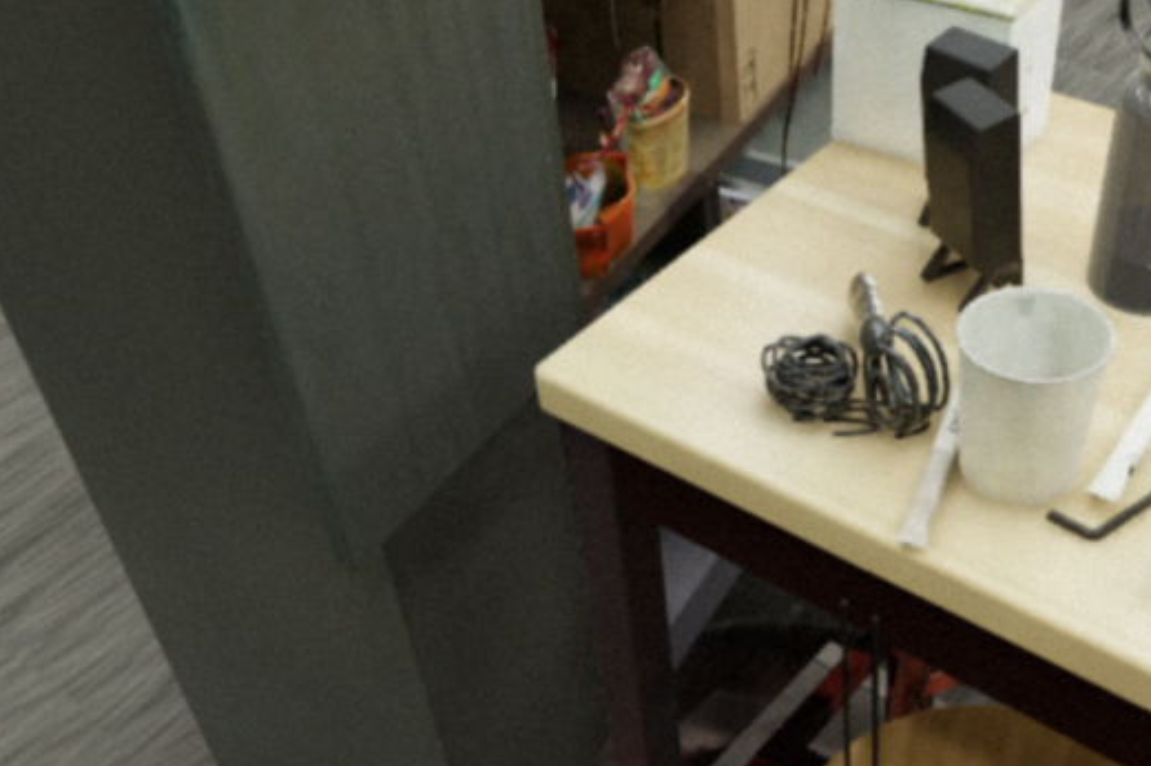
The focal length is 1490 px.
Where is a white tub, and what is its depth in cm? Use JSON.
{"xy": [1050, 366], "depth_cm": 102.0}
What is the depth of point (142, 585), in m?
1.78
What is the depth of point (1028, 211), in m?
1.27
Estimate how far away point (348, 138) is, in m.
1.20
